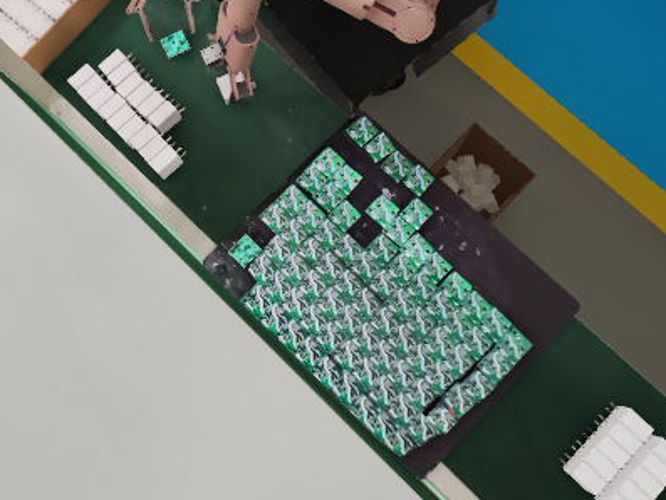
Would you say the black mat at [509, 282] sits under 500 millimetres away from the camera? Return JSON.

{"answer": false}

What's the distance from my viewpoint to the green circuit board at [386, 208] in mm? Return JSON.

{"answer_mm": 1175}

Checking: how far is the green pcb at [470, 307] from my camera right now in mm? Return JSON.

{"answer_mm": 1146}

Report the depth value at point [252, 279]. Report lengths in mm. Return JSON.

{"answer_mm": 1170}

